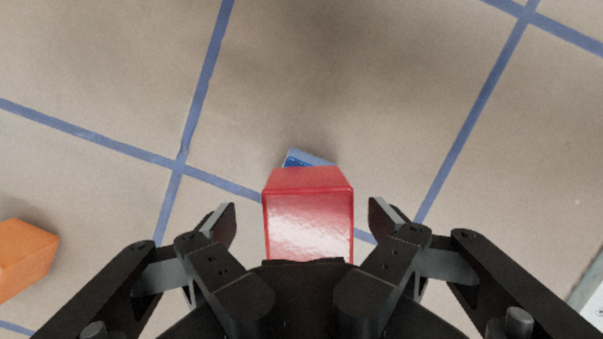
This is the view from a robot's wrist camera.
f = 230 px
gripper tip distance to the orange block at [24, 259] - 10.1 in
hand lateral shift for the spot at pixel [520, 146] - Right: 8.2 in
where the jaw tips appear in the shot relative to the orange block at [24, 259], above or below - Above
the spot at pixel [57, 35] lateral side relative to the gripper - Left
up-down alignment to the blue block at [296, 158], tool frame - Up: 1.2 in
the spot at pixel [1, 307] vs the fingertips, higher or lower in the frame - Lower
